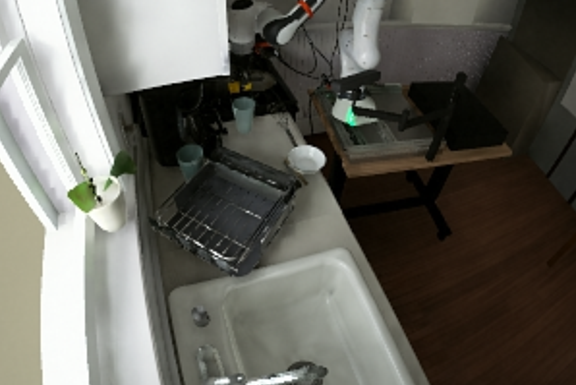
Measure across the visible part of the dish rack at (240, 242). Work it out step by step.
Physical span ~ 33.0 cm
Opposite edges: (183, 183), (274, 239)
Apparent span = sqrt((274 - 183)**2 + (239 - 183)**2) = 107 px
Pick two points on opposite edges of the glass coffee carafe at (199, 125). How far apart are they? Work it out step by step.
Physical span ~ 14.2 cm
Opposite edges: (183, 132), (220, 117)
Apparent span = sqrt((220 - 183)**2 + (132 - 117)**2) = 40 px
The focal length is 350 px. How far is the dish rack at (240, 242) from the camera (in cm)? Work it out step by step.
Depth = focal length * physical span / apparent span = 350 * 33.0 / 107 = 107.9 cm
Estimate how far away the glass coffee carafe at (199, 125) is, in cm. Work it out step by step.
Depth = focal length * physical span / apparent span = 350 * 14.2 / 40 = 124.2 cm
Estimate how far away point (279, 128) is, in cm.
141.9
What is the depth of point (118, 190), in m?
0.704
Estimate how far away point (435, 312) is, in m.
1.743
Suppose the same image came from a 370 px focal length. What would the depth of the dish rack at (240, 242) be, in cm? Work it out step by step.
Depth = focal length * physical span / apparent span = 370 * 33.0 / 107 = 114.1 cm
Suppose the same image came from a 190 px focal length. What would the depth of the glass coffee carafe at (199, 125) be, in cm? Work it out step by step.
Depth = focal length * physical span / apparent span = 190 * 14.2 / 40 = 67.5 cm
